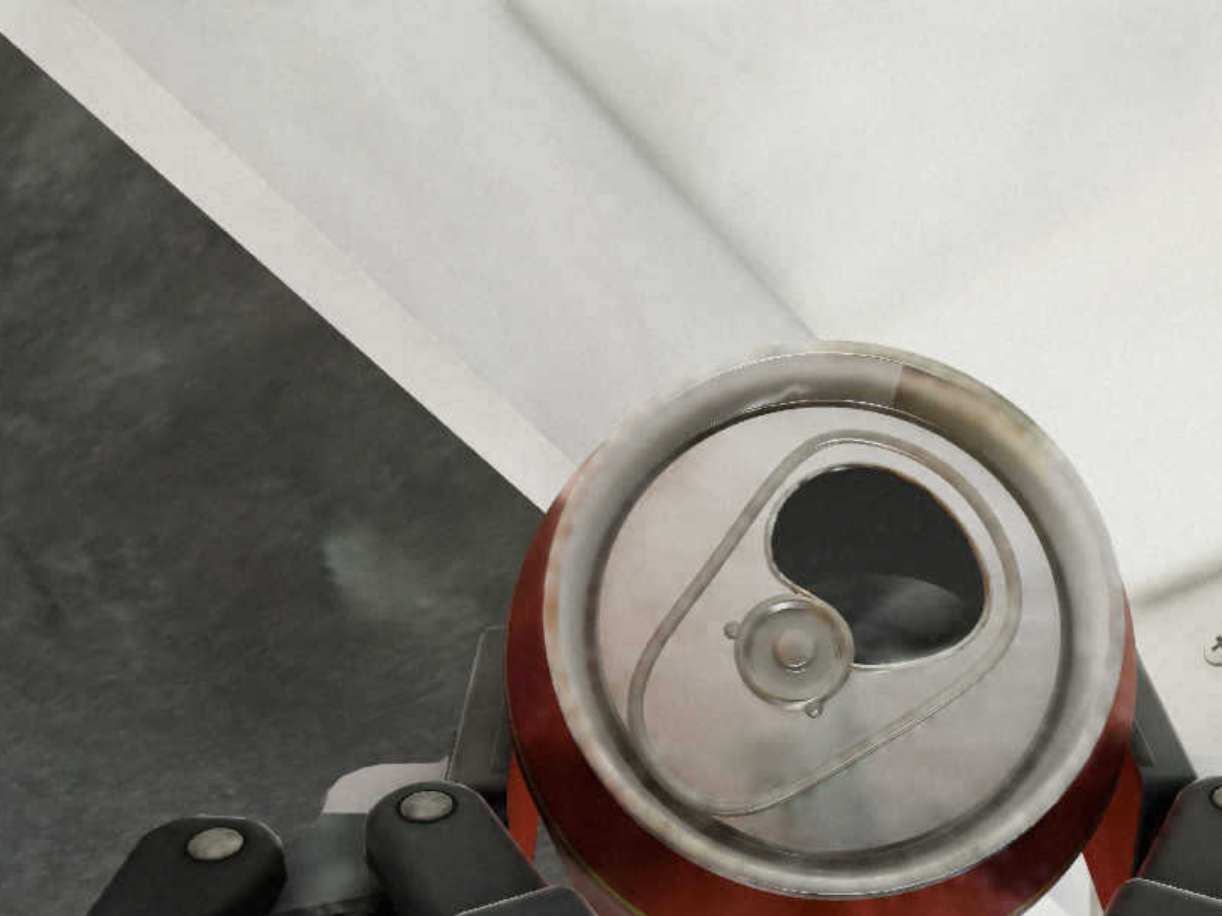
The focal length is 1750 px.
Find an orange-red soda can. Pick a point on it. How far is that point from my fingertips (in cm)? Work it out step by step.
Where the fingertips would meet: pixel (799, 672), depth ≈ 21.7 cm
Orange-red soda can: pixel (700, 728), depth ≈ 16.4 cm
Forward = object depth − fingertip depth = 16.4 − 21.7 = -5.3 cm
Right of the fingertips ≈ -1.2 cm
Down from the fingertips ≈ 0.3 cm
Total distance = √(forward² + right² + down²) = √((-5.3)² + (-1.2)² + 0.3²) = 5.4 cm
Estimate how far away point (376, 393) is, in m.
1.39
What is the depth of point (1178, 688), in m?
0.42
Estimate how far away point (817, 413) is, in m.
0.17
